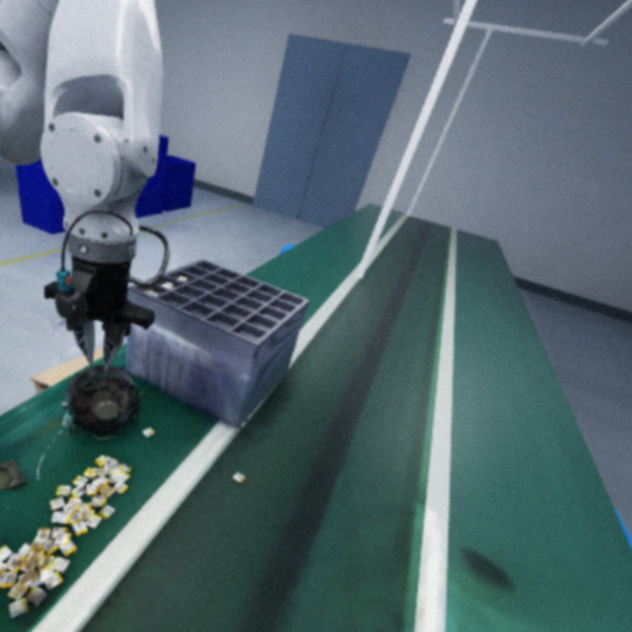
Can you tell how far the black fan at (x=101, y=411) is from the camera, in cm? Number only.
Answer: 57.2
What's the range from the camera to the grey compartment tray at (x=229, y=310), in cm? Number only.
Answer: 79.2
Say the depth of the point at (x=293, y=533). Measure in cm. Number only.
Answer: 58.6
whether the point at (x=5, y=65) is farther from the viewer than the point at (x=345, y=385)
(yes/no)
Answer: no
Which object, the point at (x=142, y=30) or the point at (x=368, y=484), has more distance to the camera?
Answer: point at (x=368, y=484)
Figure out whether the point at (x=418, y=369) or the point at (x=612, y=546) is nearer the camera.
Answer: point at (x=612, y=546)
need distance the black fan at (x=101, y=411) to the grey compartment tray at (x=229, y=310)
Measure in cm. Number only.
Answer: 32.8
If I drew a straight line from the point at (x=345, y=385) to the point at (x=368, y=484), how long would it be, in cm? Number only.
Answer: 33.8
